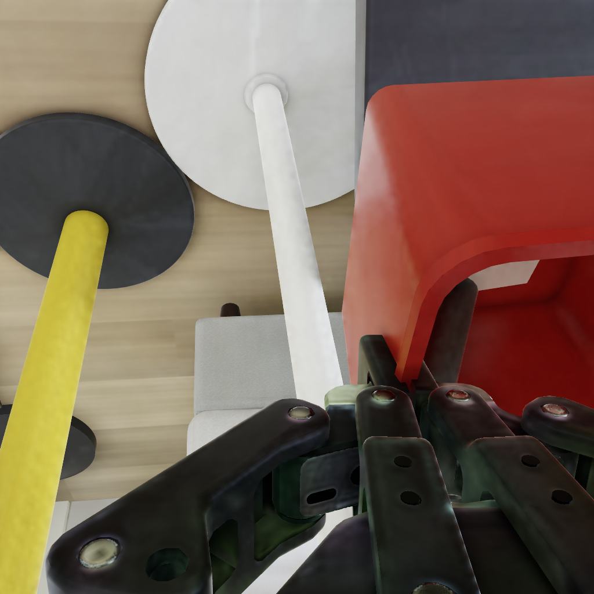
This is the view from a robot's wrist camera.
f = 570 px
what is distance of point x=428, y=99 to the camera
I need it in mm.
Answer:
roughly 169 mm
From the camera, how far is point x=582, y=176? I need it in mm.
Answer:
roughly 131 mm
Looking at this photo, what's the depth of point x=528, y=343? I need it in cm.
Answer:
roughly 25.2 cm
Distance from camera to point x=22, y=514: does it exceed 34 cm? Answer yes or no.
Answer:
yes
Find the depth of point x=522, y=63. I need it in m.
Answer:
roughly 0.373 m
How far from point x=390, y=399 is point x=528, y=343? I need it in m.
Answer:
roughly 0.158 m
